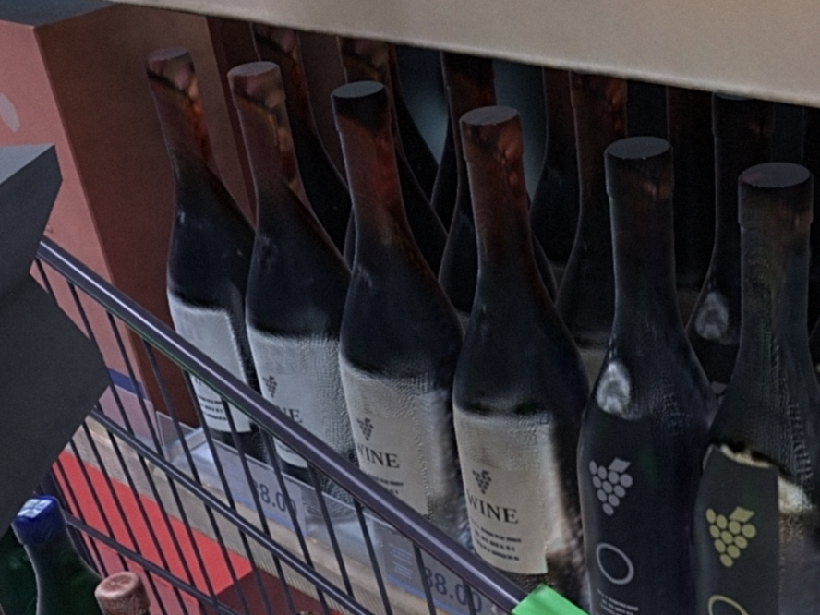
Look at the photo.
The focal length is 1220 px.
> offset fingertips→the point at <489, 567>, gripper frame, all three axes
Roughly 0.015 meters to the left, 0.249 meters down and 0.313 meters forward.
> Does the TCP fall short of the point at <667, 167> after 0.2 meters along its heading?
yes
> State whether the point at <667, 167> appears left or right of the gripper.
I'd say right.
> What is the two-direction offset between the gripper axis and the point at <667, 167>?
To center the point at <667, 167> on the tool axis, the gripper moves 0.062 meters to the right and 0.109 meters down.
